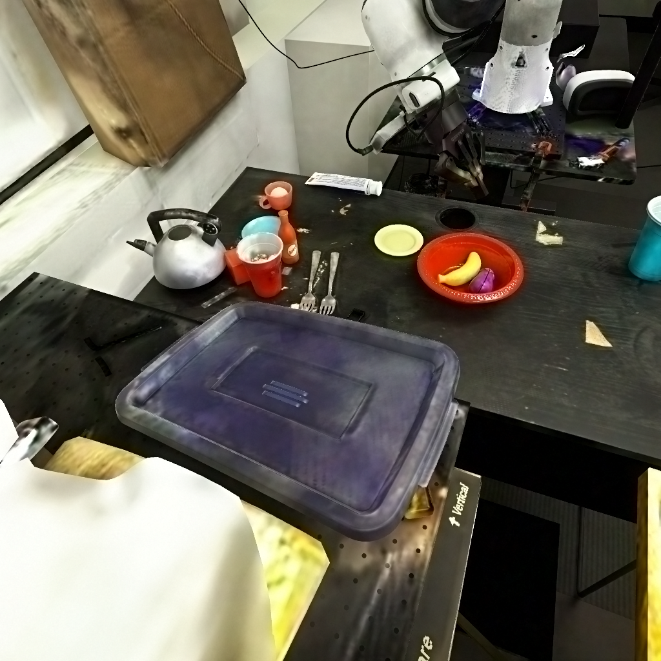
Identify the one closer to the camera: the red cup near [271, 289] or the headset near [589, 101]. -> The red cup.
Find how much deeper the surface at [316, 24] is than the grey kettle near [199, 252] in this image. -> 38.5 inches.
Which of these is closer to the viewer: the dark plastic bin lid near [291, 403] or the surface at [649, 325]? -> The dark plastic bin lid near [291, 403].
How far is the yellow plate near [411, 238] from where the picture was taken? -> 36.3 inches.
